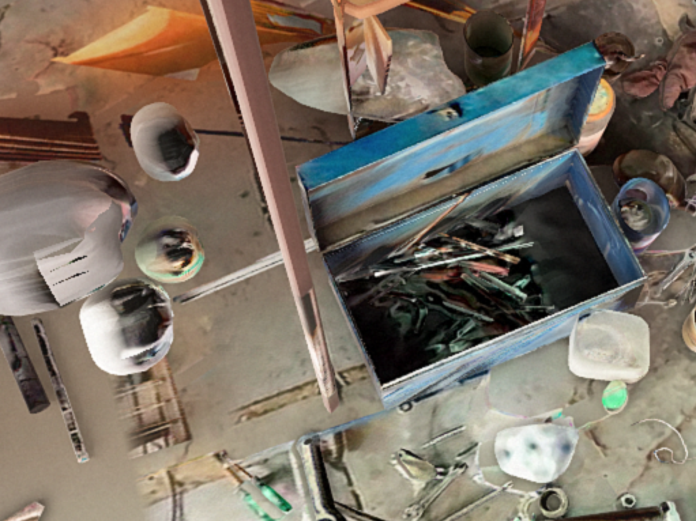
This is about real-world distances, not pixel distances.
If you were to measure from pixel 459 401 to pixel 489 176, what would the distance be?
16.98 inches

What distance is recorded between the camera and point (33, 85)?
97.20 inches

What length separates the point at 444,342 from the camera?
7.194 feet

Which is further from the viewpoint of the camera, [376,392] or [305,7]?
[305,7]

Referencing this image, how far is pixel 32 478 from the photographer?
7.210ft

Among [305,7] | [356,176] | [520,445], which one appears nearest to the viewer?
[356,176]

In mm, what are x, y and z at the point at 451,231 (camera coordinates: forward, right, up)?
(2272, 203, 56)

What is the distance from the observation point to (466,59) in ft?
7.707

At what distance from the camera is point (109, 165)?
239.9 cm

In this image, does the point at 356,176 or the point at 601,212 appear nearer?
the point at 356,176

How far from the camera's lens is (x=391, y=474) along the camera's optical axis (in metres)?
2.163

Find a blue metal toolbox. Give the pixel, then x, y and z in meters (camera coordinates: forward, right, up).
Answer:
[394, 181], at (2.079, 0.083, 0.142)

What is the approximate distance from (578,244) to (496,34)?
469 millimetres

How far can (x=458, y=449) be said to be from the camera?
2.171 m

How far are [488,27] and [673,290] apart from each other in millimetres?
643

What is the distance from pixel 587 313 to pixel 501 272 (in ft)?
0.699

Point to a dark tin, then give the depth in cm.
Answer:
(481, 63), 229.2 cm

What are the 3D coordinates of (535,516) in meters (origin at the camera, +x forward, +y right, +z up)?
(2.119, 0.344, -0.468)

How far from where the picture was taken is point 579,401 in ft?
7.177
